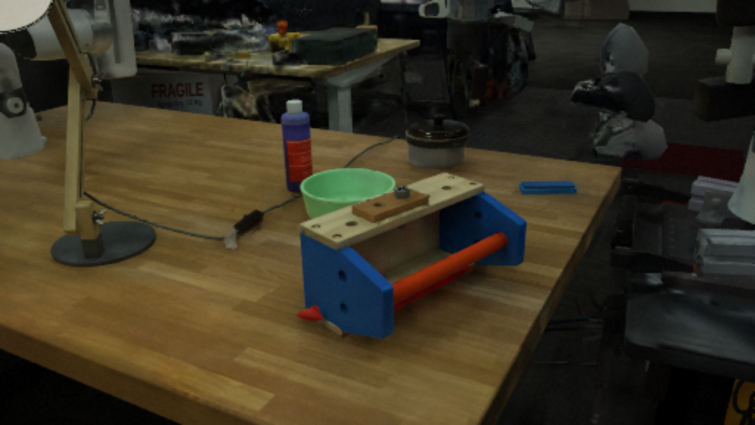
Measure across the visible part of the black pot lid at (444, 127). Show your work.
True size ~ 11.6 cm
Edges: (409, 127), (468, 127)
Size in the image = 468 - 409 = 59 px
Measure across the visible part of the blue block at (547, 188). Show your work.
True size ~ 10.0 cm
Edges: (519, 188), (576, 188)
Size in the image = 576 - 519 = 57 px
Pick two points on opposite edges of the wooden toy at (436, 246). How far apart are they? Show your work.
True size ~ 28.4 cm
Edges: (304, 294), (521, 217)
Size in the image = sqrt((521 - 304)**2 + (294 - 217)**2) = 230 px
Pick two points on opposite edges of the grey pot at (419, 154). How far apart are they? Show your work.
True size ~ 11.4 cm
Edges: (407, 148), (464, 155)
Size in the image = sqrt((464 - 407)**2 + (155 - 148)**2) = 57 px
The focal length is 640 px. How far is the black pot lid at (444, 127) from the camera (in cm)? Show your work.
Depth = focal length * true size / size in the image = 640 * 11.6 / 59 = 125.8 cm
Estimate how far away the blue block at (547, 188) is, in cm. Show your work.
Depth = focal length * true size / size in the image = 640 * 10.0 / 57 = 112.3 cm
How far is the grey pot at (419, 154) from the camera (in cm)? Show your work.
Depth = focal length * true size / size in the image = 640 * 11.4 / 57 = 128.0 cm
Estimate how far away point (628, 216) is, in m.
1.06
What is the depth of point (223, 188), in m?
1.19
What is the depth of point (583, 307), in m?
2.21
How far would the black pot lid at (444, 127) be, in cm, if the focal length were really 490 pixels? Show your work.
Depth = focal length * true size / size in the image = 490 * 11.6 / 59 = 96.3 cm
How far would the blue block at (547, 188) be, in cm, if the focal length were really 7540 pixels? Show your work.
Depth = focal length * true size / size in the image = 7540 * 10.0 / 57 = 1322.8 cm
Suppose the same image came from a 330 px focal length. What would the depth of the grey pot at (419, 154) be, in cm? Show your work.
Depth = focal length * true size / size in the image = 330 * 11.4 / 57 = 66.0 cm
